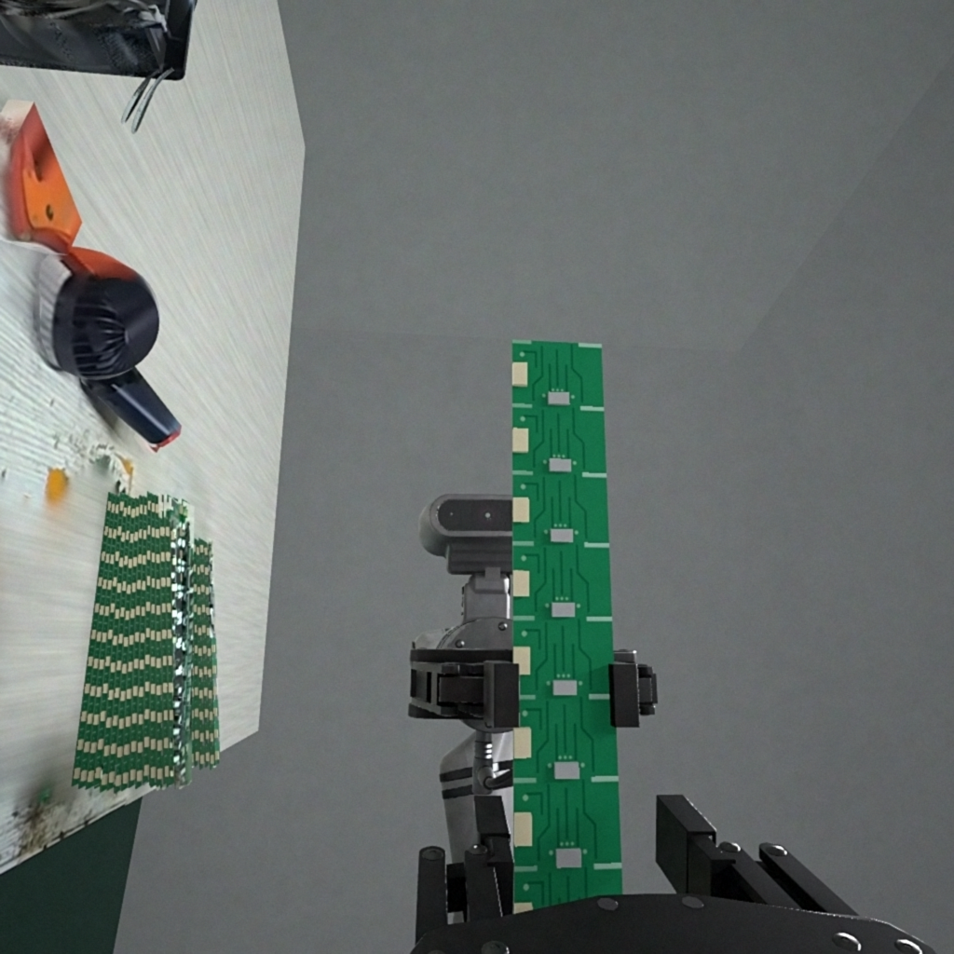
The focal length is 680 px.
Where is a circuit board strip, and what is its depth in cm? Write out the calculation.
Position in the image: (564, 566)
Edges: (512, 626), (611, 626)
Apparent size = 611 - 512 = 99 px
Actual size ≈ 3.1 cm
Distance = focal length * actual size / apparent size = 680 * 3.1 / 99 = 21.3 cm
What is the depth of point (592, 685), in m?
0.201
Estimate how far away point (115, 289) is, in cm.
49.7
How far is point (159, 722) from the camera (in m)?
0.569
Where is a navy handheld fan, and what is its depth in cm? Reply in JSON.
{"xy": [84, 294], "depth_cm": 48.1}
